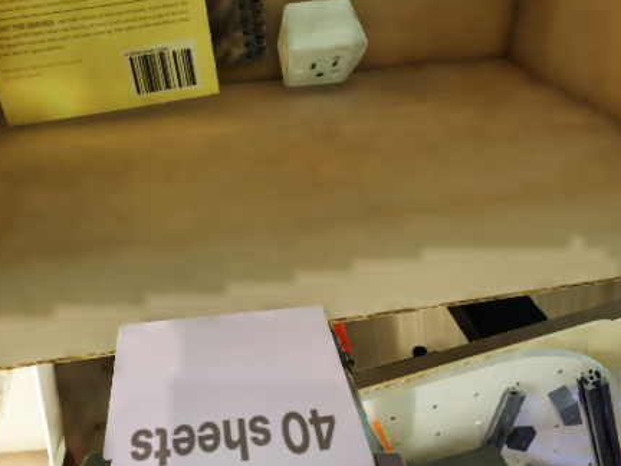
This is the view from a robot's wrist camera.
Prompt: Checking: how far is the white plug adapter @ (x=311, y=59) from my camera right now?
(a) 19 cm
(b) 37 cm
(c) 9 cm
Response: (b)

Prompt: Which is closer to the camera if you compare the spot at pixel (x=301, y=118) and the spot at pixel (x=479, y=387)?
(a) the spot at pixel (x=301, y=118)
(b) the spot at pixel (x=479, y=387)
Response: (a)

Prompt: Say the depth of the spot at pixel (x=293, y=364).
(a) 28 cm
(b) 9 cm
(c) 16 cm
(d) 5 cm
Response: (c)

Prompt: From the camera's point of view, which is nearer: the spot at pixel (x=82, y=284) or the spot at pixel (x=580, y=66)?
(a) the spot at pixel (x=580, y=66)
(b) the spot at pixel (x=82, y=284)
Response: (b)

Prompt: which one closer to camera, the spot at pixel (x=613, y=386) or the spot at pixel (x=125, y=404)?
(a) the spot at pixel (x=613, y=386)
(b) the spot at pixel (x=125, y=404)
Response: (b)

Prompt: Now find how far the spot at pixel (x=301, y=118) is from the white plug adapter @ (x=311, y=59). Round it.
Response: 4 cm

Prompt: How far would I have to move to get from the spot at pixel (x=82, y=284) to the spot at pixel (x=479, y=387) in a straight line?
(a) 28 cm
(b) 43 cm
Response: (b)

